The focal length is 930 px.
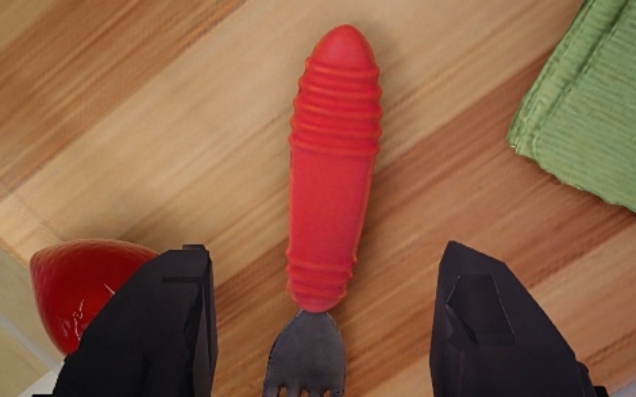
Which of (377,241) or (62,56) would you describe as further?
(377,241)

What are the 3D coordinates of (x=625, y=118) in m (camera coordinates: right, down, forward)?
(0.081, -0.021, 0.244)

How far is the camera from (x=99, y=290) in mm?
238

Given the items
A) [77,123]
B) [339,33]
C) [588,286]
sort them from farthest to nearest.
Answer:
[588,286], [77,123], [339,33]

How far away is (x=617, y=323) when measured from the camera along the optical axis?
0.282m

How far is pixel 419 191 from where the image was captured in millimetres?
263

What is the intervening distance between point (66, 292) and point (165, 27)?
0.073 metres

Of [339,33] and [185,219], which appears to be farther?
[185,219]

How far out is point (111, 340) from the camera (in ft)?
0.451

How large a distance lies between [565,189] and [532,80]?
0.035 metres

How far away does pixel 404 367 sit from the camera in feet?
0.951

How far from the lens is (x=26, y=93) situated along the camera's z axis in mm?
252

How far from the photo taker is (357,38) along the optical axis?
0.773ft

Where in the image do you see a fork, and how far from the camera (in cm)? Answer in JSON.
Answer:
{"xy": [340, 126], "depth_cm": 23.9}

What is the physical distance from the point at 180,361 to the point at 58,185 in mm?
144

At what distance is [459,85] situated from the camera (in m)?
0.249

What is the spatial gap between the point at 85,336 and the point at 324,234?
0.120 m

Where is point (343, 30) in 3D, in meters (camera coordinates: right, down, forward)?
(0.006, -0.042, 0.236)
